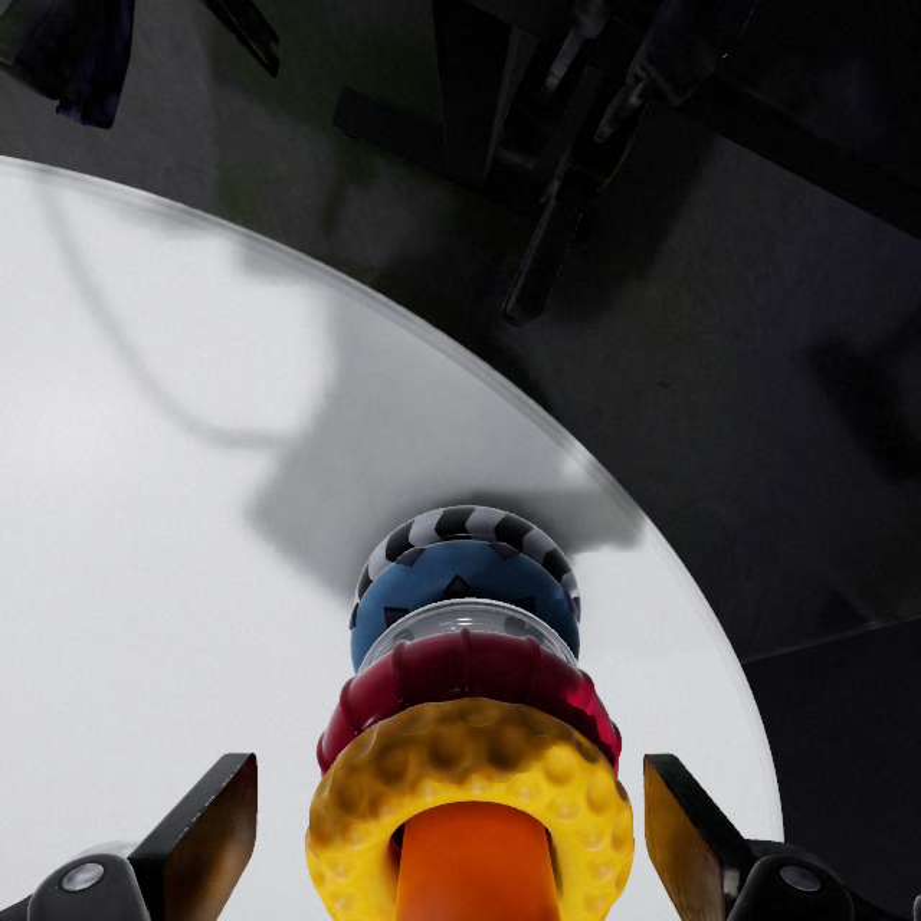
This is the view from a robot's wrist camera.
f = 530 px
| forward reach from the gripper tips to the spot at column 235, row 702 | 155 mm |
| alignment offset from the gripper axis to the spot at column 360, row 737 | 23 mm to the left, then 3 mm up |
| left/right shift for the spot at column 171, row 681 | 148 mm to the left |
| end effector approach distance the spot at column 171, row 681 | 150 mm |
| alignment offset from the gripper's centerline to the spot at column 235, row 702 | 117 mm to the left, then 45 mm down |
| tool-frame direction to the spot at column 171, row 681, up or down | down |
